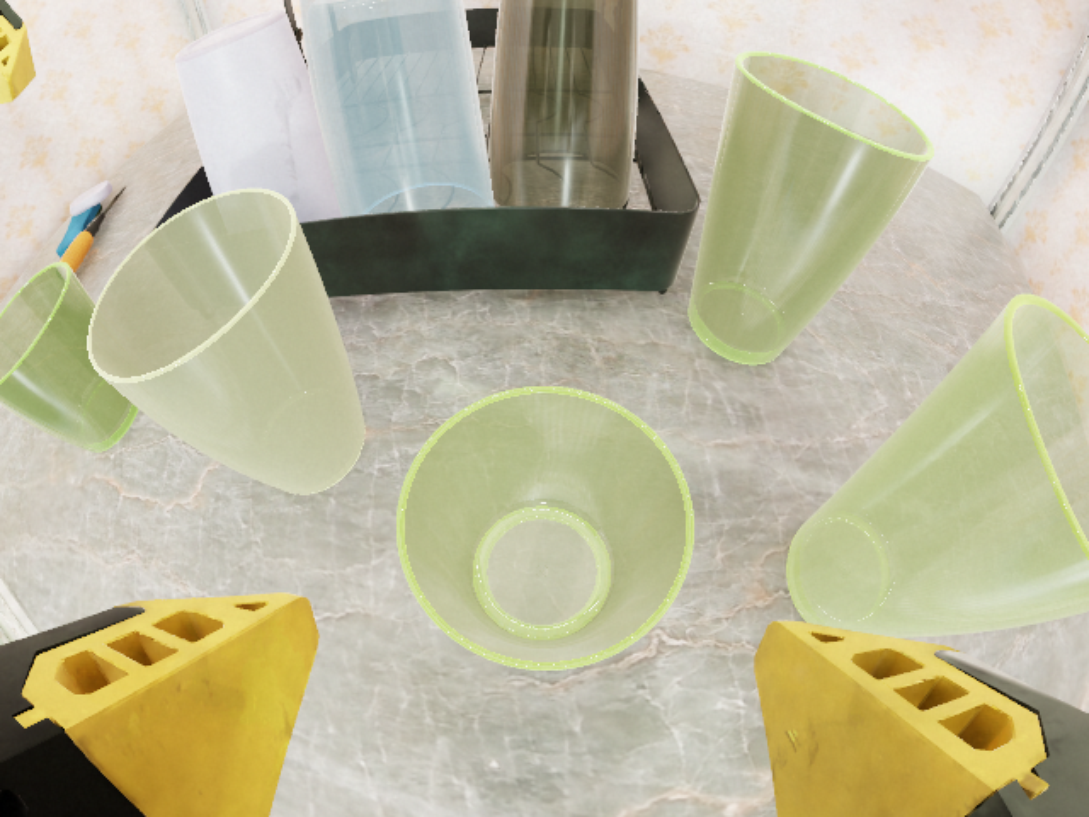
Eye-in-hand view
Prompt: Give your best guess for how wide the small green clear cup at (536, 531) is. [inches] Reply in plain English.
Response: Roughly 2.9 in.

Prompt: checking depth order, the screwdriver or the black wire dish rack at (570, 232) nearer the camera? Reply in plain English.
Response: It's the black wire dish rack.

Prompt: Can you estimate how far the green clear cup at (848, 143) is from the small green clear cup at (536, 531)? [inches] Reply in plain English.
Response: Close to 7.0 in.

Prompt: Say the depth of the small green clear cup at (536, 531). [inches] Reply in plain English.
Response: About 7.2 in.

